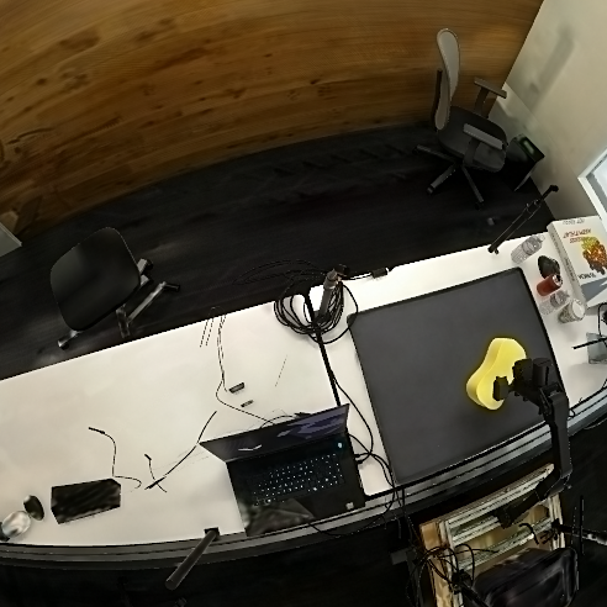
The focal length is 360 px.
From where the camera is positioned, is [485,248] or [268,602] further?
[268,602]

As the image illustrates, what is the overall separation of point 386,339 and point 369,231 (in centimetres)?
115.0

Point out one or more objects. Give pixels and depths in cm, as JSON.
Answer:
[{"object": "black case", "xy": [106, 490], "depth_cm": 102.5}, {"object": "black laptop", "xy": [311, 479], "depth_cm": 105.6}, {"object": "office chair", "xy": [484, 138], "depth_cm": 167.2}]

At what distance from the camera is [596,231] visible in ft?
4.513

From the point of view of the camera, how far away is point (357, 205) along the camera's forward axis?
2.283m

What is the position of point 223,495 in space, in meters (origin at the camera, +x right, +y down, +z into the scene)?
(-0.256, 0.634, 1.049)

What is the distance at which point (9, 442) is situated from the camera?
105.4 centimetres

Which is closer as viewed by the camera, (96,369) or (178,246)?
(96,369)

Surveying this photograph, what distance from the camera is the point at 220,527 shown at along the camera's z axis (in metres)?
1.011

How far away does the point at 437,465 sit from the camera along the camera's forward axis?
3.601 ft

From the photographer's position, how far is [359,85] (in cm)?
208.1

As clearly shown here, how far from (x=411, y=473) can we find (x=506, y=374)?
1.491 ft

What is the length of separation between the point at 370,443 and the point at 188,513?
26.24 inches

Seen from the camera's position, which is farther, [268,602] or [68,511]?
[268,602]

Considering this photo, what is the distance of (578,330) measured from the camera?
1267 millimetres

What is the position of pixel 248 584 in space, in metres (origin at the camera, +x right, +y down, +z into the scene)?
(-0.275, 1.543, 1.536)

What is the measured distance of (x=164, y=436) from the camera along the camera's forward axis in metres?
1.106

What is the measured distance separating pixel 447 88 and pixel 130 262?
6.207ft
